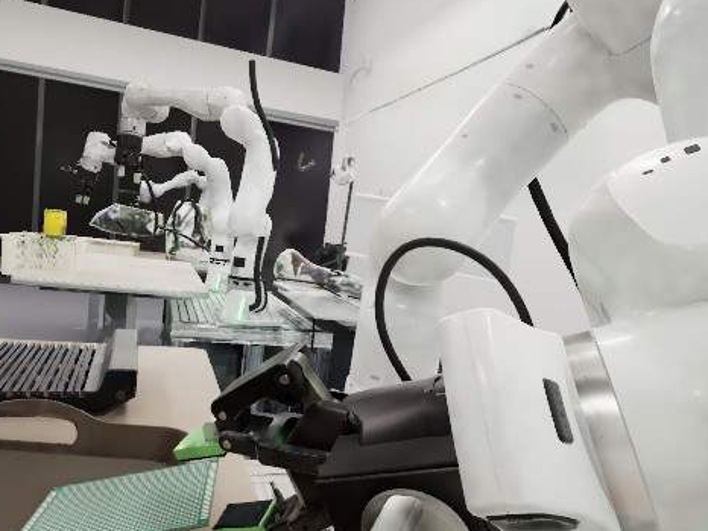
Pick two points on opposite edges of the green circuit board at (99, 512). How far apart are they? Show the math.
Physical size ≈ 12.0 cm
Edge pixels: (23, 527), (214, 491)
Size in pixels = √((214 - 23)² + (527 - 491)²) = 194 px
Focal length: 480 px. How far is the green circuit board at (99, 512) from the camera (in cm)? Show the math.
Distance from the camera = focal length · physical size / size in pixels = 480 · 12.0 / 194 = 29.7 cm
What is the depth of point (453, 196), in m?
0.486
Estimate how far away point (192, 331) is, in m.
1.593
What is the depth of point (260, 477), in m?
0.675
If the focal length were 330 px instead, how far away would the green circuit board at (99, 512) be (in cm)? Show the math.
Distance from the camera = focal length · physical size / size in pixels = 330 · 12.0 / 194 = 20.4 cm
